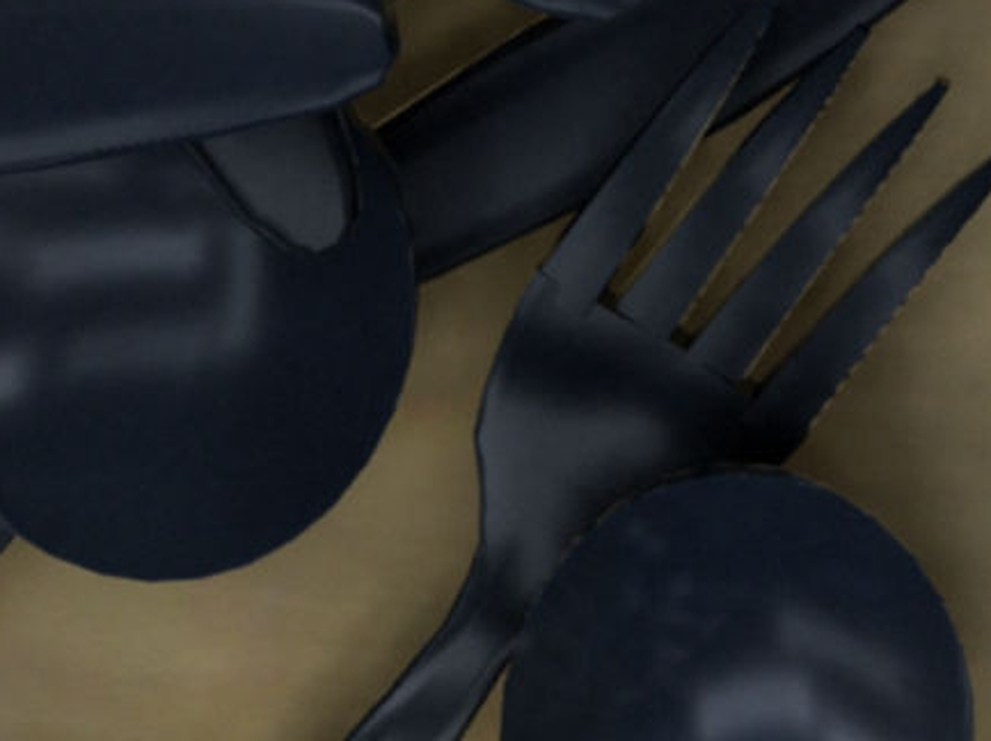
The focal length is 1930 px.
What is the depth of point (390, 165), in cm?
12.3
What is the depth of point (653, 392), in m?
0.145
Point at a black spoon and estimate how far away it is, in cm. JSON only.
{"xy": [758, 632], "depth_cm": 15.2}
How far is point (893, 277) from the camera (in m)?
0.132
